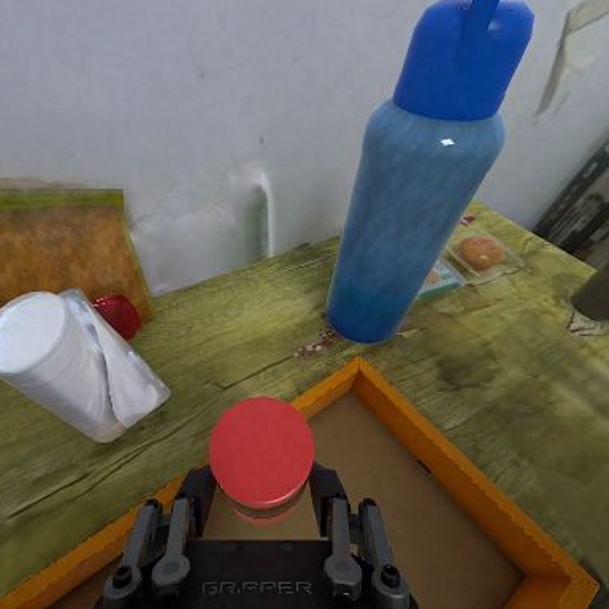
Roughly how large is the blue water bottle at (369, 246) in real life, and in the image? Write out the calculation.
Physical size ≈ 23.1 cm
Endpoints: (328, 319), (443, 120)
Apparent size = sqrt((443 - 328)^2 + (319 - 120)^2) = 230 px
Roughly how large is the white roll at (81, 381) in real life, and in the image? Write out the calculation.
Physical size ≈ 16.3 cm
Endpoints: (9, 301), (125, 431)
Apparent size = sqrt((125 - 9)^2 + (431 - 301)^2) = 174 px
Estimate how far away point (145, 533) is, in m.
0.105
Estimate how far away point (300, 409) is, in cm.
29.7
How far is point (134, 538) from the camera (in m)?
0.102
